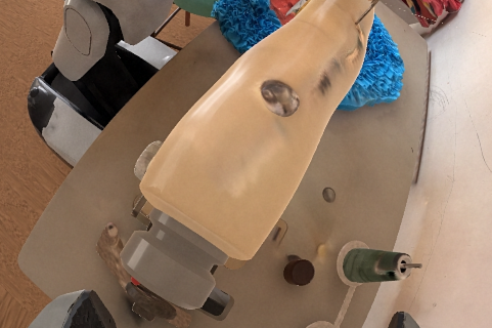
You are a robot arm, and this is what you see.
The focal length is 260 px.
By how much, and which way, is the cream sewing machine near (191, 180) off to the side of the gripper? Answer in m. 0.036 m to the left
left or right of the gripper, the green thread cone near (381, 260)? right
what's the forward distance to the cream sewing machine near (191, 180) from the fingertips along the tool axis
Answer in m. 0.075 m
Shift the hand to face the spot at pixel (247, 198): how much over and up or down? Answer in m. 0.003 m to the left, 0.017 m up
Along the viewing direction, how far away is the spot at pixel (204, 209)? Answer in m. 0.153 m
Quick one: depth of the green thread cone near (381, 260)? Answer in m. 0.311 m
